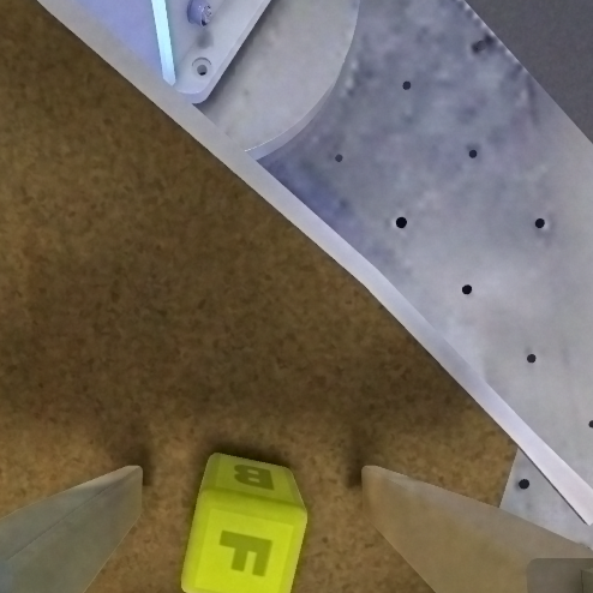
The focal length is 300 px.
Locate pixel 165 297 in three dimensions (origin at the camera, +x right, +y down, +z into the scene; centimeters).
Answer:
(-5.4, 0.2, 11.4)

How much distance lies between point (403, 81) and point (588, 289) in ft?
0.94

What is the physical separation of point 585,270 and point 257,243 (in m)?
0.41

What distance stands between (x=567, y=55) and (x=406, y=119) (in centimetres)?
147.5

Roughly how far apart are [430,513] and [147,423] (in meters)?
0.10

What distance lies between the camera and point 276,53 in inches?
13.44

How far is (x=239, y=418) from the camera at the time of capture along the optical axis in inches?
4.40

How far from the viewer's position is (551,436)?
364 mm

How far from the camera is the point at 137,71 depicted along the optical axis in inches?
4.91

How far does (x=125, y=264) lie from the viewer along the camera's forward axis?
0.369 ft

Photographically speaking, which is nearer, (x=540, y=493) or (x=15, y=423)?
(x=15, y=423)

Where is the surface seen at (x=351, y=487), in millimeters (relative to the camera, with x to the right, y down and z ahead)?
(20, 80, 116)

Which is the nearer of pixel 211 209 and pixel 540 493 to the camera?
pixel 211 209

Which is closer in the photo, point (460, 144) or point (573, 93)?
point (460, 144)

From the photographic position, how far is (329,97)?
37.0cm

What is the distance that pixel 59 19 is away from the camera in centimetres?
12.2

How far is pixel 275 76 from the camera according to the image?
338 mm
